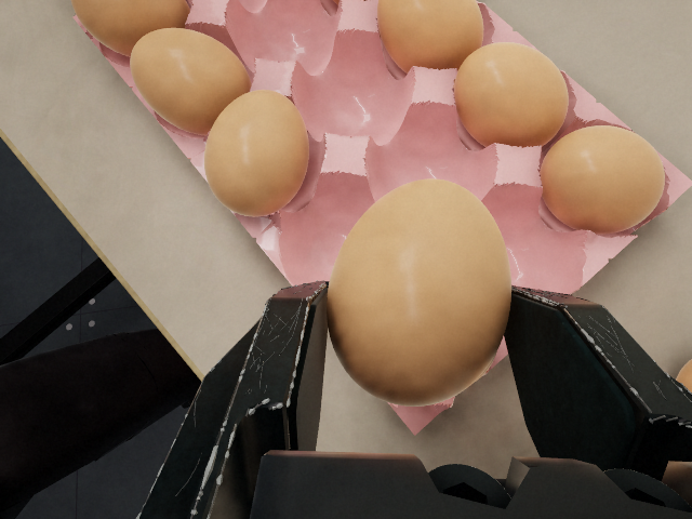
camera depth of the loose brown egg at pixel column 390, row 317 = 8.1 centimeters
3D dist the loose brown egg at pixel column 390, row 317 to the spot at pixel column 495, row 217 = 12.1 centimeters
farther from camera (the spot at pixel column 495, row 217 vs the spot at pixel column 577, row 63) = the spot at pixel column 577, row 63
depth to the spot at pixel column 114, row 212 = 20.7 centimeters
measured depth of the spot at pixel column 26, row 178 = 112.0 centimeters
